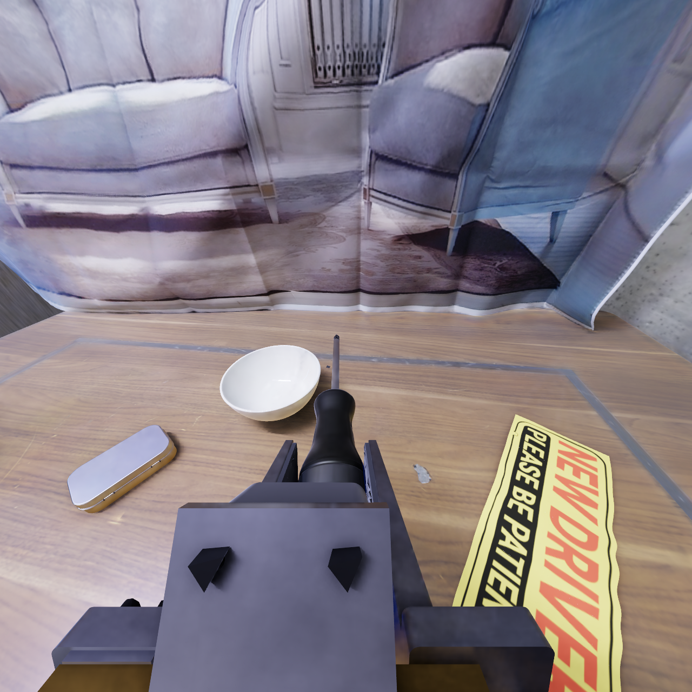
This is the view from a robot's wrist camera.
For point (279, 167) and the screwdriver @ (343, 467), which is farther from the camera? point (279, 167)
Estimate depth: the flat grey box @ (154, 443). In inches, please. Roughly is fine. 12 in
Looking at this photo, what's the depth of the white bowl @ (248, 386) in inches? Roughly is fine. 15 in
